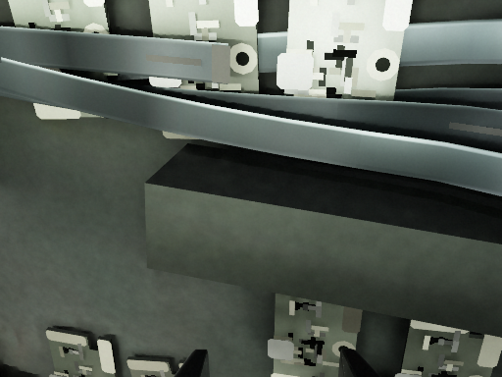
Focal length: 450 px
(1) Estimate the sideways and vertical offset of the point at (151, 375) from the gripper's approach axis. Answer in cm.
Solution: 3.5 to the left, 2.7 down
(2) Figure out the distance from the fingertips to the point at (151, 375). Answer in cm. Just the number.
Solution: 5.1
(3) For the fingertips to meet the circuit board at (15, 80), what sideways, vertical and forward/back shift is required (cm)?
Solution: 5.5 to the left, 6.1 up, 2.0 forward
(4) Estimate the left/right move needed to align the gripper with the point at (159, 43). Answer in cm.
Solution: 2.2 to the left
